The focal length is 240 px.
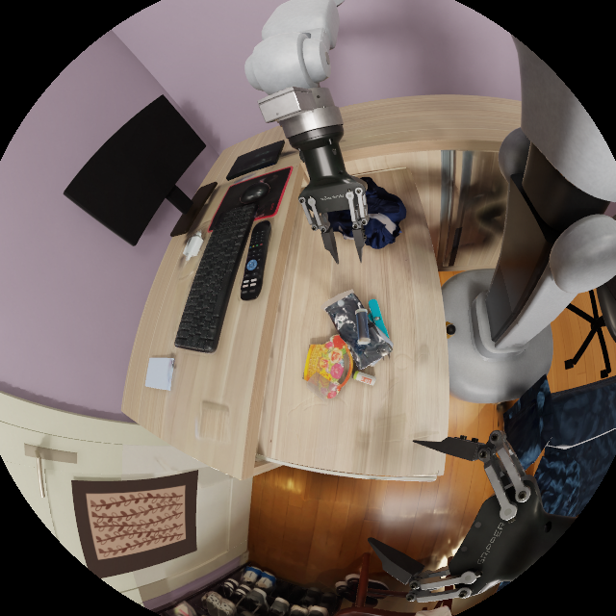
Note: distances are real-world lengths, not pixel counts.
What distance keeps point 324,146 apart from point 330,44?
0.178 metres

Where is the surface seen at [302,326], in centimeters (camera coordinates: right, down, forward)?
(-1.1, 3.8, 47.6)

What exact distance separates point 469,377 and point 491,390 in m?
0.104

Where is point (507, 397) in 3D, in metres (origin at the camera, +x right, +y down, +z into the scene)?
(0.728, 0.328, 0.594)

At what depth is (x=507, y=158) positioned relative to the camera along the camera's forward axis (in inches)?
9.34

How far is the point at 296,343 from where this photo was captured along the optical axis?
1.529 ft

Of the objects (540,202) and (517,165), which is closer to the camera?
(540,202)

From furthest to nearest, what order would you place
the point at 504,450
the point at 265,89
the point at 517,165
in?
1. the point at 517,165
2. the point at 265,89
3. the point at 504,450

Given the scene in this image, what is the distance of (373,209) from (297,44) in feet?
1.329

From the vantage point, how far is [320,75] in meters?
0.173

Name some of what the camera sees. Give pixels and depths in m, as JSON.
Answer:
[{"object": "shiny dark pouch", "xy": [340, 307], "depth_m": 0.421}, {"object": "remote control", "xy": [256, 254], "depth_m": 0.463}, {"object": "pale flat rectangle", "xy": [165, 367], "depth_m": 0.466}, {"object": "flower basket card", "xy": [320, 361], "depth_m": 0.421}, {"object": "black keyboard", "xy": [215, 285], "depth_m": 0.474}, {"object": "black notebook", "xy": [247, 166], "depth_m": 0.683}]

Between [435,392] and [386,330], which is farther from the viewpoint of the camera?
[386,330]

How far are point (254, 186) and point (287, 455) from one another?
2.079ft

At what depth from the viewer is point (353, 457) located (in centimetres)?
33.8

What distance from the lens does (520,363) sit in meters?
0.592

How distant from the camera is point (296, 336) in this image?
1.549ft

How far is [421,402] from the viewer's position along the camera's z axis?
0.334m

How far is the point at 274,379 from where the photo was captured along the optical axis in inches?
17.81
